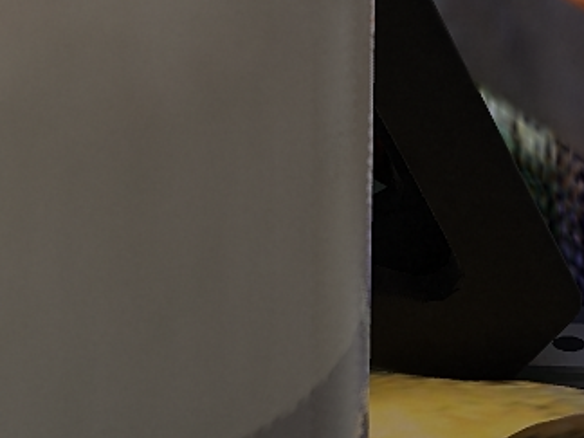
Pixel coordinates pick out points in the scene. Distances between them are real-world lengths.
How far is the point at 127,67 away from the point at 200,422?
2.5 centimetres

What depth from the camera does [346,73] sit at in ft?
0.804

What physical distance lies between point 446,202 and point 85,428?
182 millimetres

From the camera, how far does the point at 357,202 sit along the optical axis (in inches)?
9.92

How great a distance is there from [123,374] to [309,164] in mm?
18

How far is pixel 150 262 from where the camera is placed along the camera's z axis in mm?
233

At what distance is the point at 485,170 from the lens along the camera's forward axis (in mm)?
413

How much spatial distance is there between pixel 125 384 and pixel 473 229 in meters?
0.184

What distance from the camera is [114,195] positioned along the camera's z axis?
23.0cm

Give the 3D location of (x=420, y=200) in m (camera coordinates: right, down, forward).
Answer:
(0.014, -0.002, 0.444)

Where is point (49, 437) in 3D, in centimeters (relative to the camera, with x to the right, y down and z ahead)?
(-1.4, 1.3, 23.4)

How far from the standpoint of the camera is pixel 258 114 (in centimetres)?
23.5

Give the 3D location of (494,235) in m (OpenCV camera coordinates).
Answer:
(0.021, 0.002, 0.418)

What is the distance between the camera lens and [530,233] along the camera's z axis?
0.420m

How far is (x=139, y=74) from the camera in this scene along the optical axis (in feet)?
0.749

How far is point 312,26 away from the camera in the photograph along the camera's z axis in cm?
23.9
